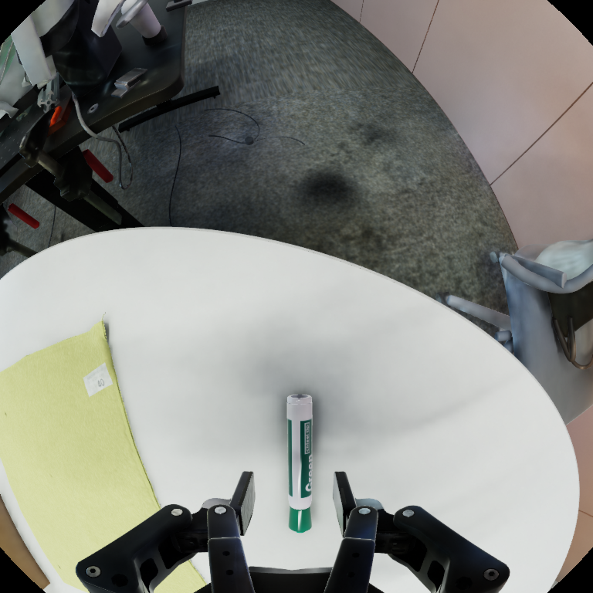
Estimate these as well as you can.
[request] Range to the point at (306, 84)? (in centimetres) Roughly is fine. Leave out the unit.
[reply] 115
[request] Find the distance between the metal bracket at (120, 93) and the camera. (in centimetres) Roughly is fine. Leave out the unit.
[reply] 21
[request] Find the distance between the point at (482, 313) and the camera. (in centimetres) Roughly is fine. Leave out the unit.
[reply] 80
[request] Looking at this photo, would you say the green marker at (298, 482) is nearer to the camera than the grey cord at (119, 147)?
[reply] Yes.
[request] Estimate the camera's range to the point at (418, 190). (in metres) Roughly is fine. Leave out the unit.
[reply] 1.02
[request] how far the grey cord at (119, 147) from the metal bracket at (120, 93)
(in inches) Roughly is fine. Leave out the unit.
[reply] 3
